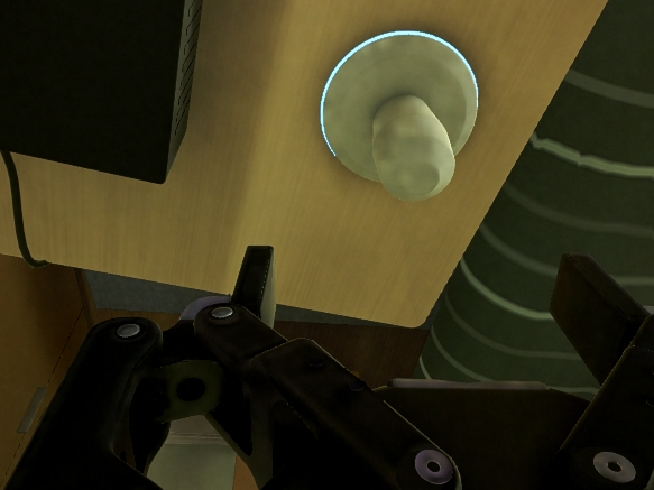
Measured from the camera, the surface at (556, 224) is 47.7 in away.
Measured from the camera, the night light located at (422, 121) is 13.5 in away.
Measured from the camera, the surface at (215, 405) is 4.4 in away.
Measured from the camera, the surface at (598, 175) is 44.0 in away.
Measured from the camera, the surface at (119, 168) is 14.3 in away.
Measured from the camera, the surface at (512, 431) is 3.4 in away.
